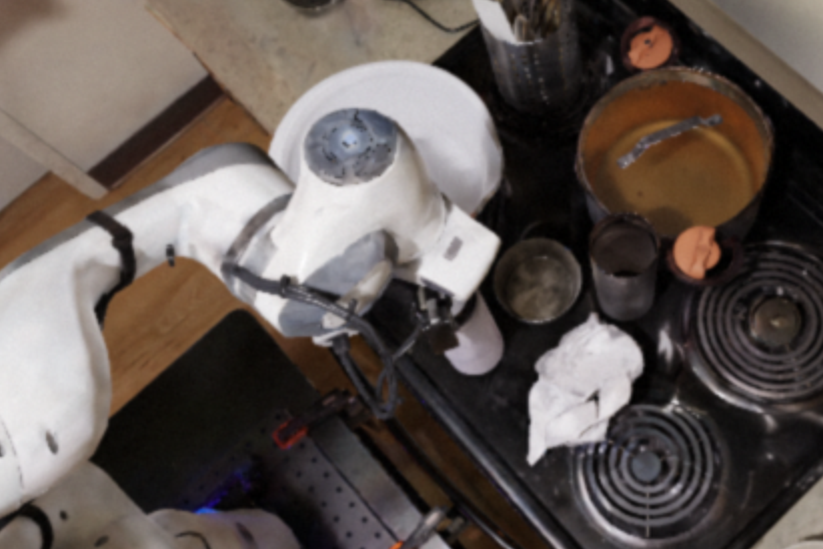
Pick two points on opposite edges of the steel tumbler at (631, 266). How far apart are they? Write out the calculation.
Actual span ≈ 7.0 cm
Edges: (592, 266), (656, 266)
Span in the image = 656 − 592 = 64 px
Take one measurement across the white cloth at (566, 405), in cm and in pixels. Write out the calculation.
Actual span ≈ 19.2 cm
Edges: (530, 464), (616, 328)
Span in the image = √((616 − 530)² + (464 − 328)²) = 161 px
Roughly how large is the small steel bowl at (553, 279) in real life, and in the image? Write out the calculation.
Actual span ≈ 11.2 cm
Edges: (506, 311), (568, 249)
Span in the image = √((568 − 506)² + (311 − 249)²) = 88 px
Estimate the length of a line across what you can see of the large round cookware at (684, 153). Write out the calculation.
Actual span ≈ 22.9 cm
Edges: (588, 111), (764, 189)
Span in the image = √((764 − 588)² + (189 − 111)²) = 193 px
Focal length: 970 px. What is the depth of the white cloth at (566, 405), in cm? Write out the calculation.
Depth = focal length × actual span ÷ span in the image = 970 × 19.2 ÷ 161 = 115.7 cm
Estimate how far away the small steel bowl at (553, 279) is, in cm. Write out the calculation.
Depth = focal length × actual span ÷ span in the image = 970 × 11.2 ÷ 88 = 123.5 cm
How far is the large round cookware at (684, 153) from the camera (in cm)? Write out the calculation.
Depth = focal length × actual span ÷ span in the image = 970 × 22.9 ÷ 193 = 115.1 cm
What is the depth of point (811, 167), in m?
1.248
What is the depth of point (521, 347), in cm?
123.0
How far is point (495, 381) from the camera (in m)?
1.220
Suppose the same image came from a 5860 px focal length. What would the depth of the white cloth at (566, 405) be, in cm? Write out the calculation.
Depth = focal length × actual span ÷ span in the image = 5860 × 19.2 ÷ 161 = 698.8 cm
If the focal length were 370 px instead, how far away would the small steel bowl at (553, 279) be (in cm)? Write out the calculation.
Depth = focal length × actual span ÷ span in the image = 370 × 11.2 ÷ 88 = 47.1 cm
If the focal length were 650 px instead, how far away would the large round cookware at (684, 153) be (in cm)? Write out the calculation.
Depth = focal length × actual span ÷ span in the image = 650 × 22.9 ÷ 193 = 77.1 cm
